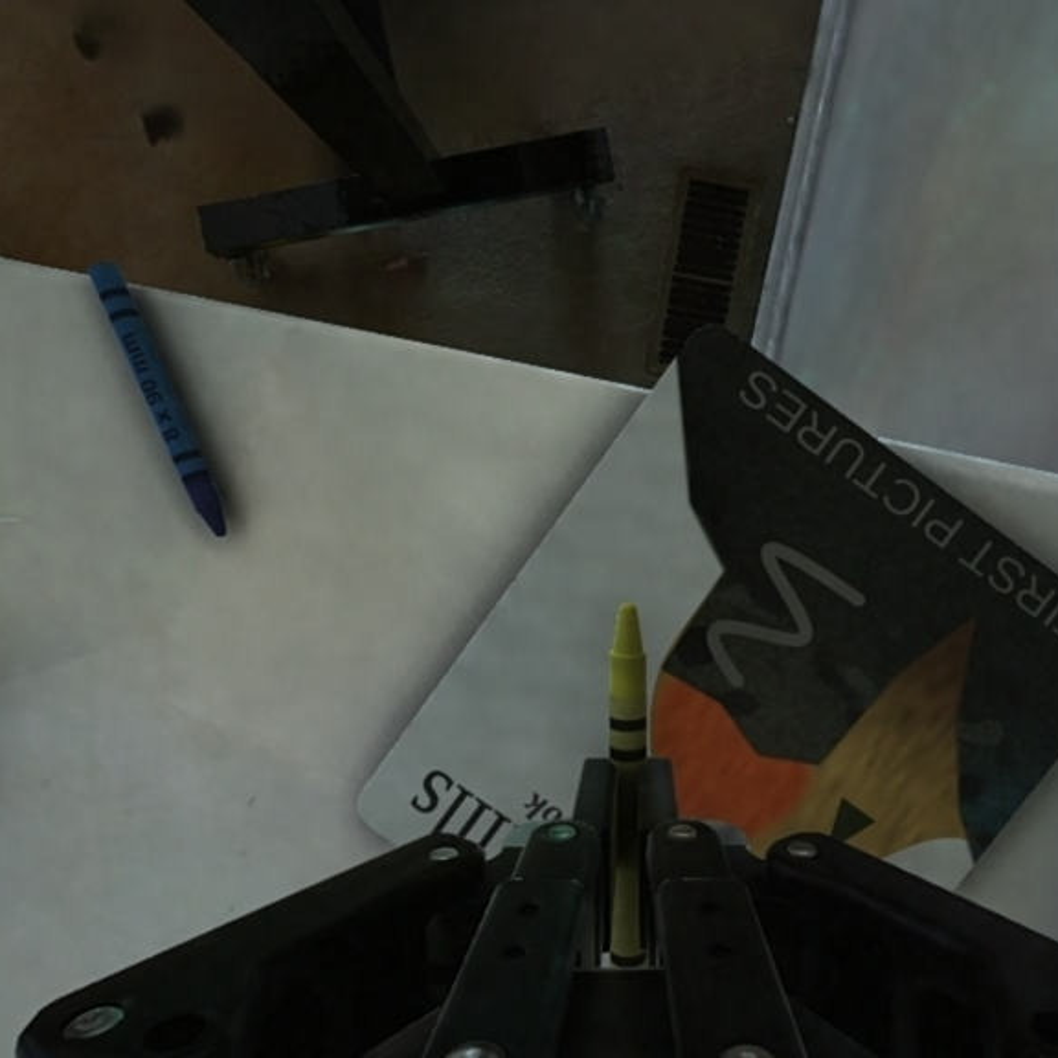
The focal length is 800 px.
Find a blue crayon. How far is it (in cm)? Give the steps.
Position in the image: (103, 280)
Opposite edges: (99, 262), (222, 536)
Size in the image = √((222 - 99)² + (536 - 262)²) = 300 px
Actual size ≈ 8.6 cm
Depth = focal length · actual size / size in the image = 800 · 8.6 / 300 = 22.9 cm
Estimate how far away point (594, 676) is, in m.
0.233
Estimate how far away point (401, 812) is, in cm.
23.7
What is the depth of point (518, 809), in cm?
23.6
